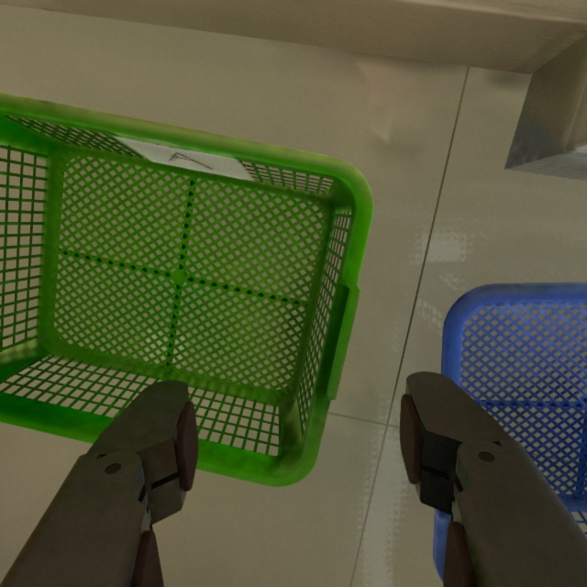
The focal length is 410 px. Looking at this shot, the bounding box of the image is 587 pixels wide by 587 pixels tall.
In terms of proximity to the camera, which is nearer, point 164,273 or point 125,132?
point 125,132

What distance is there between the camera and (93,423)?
359 millimetres

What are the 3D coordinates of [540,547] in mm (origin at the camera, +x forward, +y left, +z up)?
(100, -61, -63)

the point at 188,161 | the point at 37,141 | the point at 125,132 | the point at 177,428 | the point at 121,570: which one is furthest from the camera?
the point at 37,141

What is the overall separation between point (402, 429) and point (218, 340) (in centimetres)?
27.5

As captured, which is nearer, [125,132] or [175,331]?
[125,132]

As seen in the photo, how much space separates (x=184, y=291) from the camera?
417mm

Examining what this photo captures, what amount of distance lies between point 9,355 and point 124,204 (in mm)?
190

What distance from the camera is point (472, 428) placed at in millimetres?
148

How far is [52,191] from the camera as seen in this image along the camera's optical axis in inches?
16.14

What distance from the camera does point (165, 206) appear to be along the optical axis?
1.324ft

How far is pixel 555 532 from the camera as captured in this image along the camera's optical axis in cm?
10.4

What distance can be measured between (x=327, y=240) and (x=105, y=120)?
8.24 inches

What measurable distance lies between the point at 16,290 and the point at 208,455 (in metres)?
0.249

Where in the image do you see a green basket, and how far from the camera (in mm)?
(196, 163), 350 mm

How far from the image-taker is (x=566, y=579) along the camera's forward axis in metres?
0.092

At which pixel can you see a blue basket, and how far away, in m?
(463, 304), 0.303 m

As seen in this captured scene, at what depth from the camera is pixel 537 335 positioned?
1.291 feet

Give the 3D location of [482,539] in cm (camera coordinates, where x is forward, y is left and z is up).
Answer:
(10.3, -4.8, -6.2)
